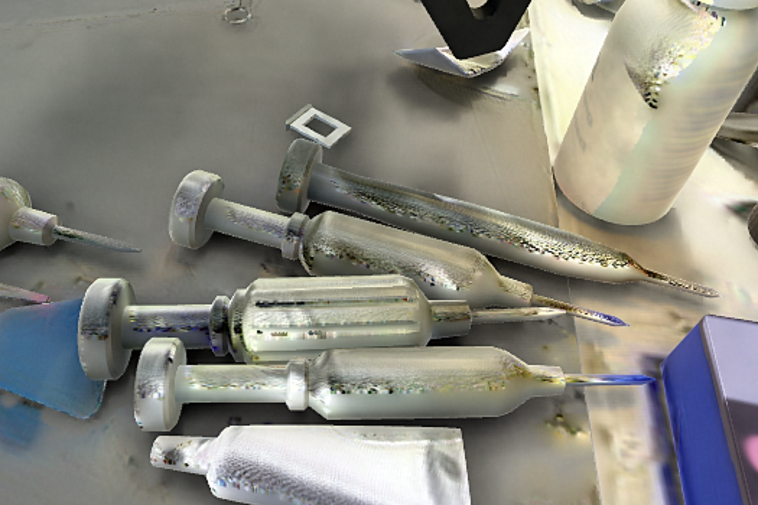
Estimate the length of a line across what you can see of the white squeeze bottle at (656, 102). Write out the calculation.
Physical size ~ 3.4 cm
Endpoints: (590, 74), (718, 129)
Size in the image = sqrt((718 - 590)**2 + (129 - 74)**2) = 139 px
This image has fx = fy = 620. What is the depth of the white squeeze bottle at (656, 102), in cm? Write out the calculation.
Distance from the camera = focal length * physical size / size in the image = 620 * 3.4 / 139 = 15.2 cm
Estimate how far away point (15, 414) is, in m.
0.13
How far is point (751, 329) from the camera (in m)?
0.13
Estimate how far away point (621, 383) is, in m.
0.14
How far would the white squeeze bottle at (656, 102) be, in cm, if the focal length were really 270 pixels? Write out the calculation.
Distance from the camera = focal length * physical size / size in the image = 270 * 3.4 / 139 = 6.6 cm
